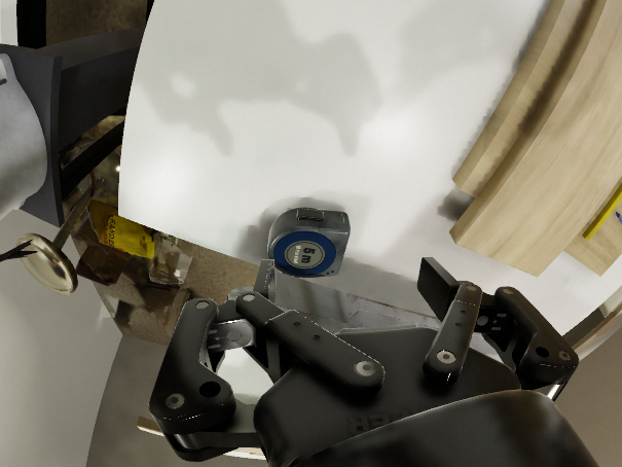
viewer distance to the light wooden panel at (545, 51): 5.2in
range to the yellow straightedge bar at (600, 220): 9.1in
the surface at (412, 337) z distance from camera: 3.5in
direct distance the yellow straightedge bar at (600, 220)–the light wooden panel at (545, 51): 9.9in
which farther the surface at (15, 117) or the surface at (295, 394): the surface at (15, 117)
